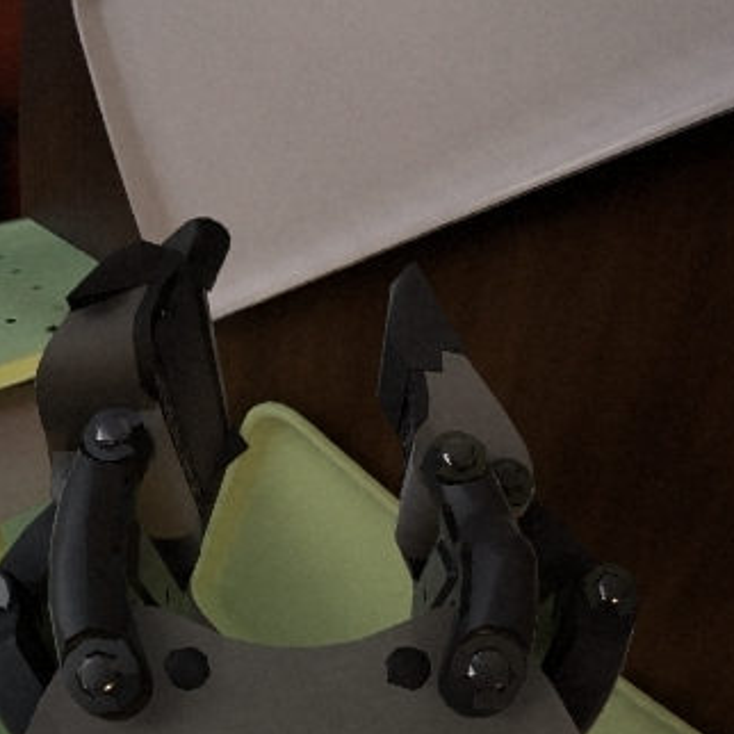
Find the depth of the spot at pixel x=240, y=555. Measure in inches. 13.3
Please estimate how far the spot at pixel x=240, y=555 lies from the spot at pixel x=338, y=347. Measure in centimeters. 17.1
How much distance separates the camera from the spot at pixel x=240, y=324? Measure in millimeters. 268
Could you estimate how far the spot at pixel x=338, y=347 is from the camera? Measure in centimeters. 23.7
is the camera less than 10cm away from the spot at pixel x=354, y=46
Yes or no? no
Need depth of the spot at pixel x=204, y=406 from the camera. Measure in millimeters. 112
